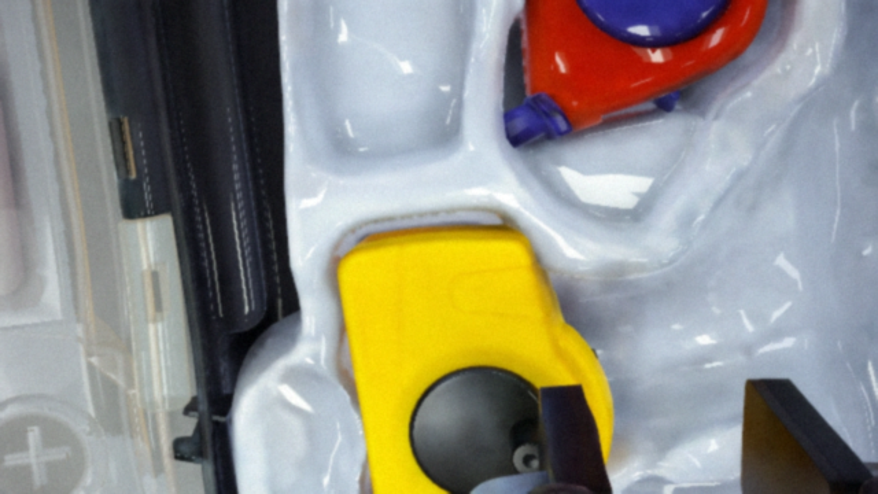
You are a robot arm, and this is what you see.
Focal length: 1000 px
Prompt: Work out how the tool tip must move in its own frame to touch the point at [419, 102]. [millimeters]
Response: left 42; up 49; forward 57

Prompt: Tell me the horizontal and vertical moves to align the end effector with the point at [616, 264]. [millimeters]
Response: left 1; up 17

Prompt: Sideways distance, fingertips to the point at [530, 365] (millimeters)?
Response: left 19

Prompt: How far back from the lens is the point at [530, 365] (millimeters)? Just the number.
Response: 204

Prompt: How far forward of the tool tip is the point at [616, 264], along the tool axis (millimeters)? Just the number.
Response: 46

